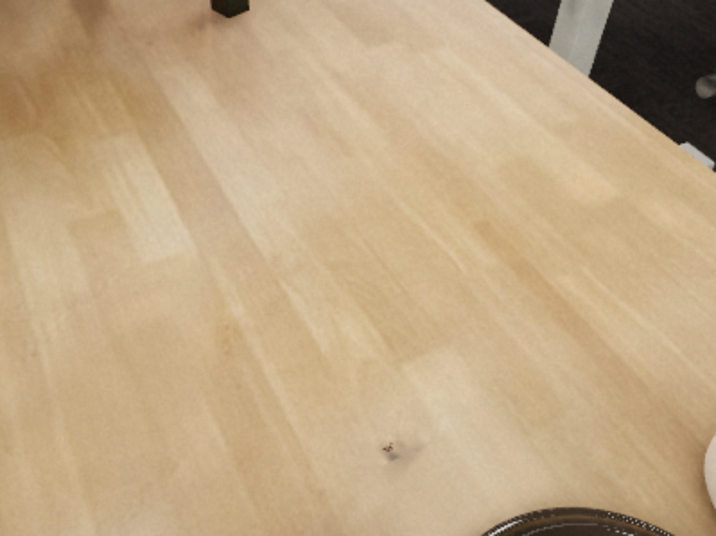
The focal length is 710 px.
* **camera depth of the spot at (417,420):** 283 millimeters
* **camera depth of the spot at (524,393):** 295 millimeters
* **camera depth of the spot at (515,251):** 355 millimeters
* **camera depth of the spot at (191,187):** 376 millimeters
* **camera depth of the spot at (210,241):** 348 millimeters
